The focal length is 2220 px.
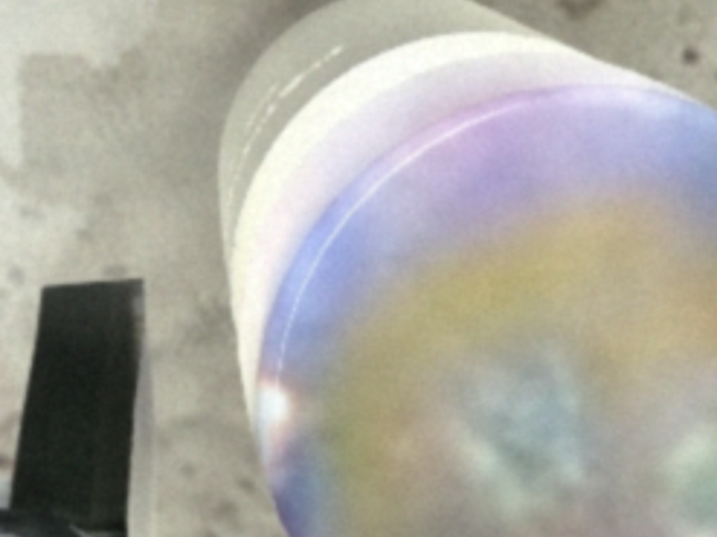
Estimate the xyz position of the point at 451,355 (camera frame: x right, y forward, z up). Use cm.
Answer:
(0.6, 15.6, -0.6)

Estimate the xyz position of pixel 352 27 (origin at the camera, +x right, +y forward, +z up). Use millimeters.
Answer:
(-1, 233, 25)

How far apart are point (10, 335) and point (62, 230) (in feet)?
0.051

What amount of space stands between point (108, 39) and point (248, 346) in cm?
12.3

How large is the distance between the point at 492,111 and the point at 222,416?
14.4 centimetres

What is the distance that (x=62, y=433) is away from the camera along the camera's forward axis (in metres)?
0.135

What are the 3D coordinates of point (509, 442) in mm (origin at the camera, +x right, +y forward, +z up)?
(11, 157, -12)

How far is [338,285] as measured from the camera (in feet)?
0.506

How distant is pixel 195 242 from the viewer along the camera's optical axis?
0.287 metres

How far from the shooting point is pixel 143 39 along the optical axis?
0.282 metres

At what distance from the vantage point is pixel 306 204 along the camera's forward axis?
0.533 feet

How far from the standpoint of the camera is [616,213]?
15.4 centimetres

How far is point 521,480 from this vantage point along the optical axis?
158 mm

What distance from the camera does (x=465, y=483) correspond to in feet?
0.517

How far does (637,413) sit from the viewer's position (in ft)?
0.515

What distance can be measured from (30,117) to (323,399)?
0.136m
